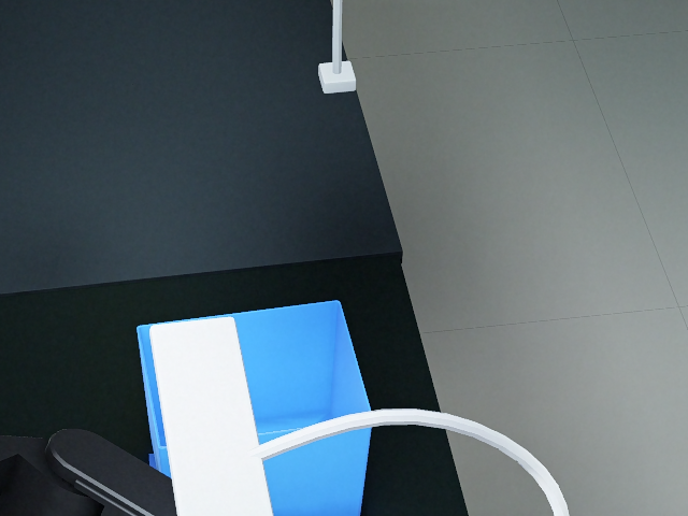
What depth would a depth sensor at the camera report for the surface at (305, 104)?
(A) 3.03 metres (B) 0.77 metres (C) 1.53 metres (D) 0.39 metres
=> (A) 3.03 metres
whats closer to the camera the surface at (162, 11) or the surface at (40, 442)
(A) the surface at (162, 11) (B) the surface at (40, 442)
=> (B) the surface at (40, 442)
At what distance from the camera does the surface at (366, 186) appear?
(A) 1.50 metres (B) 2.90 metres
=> (B) 2.90 metres
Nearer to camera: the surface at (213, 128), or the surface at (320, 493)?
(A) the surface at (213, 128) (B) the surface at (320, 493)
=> (B) the surface at (320, 493)
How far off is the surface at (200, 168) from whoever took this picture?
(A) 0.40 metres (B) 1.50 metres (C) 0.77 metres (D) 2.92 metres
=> (D) 2.92 metres
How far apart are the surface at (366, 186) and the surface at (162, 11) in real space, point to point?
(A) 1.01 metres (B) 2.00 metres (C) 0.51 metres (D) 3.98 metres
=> (C) 0.51 metres
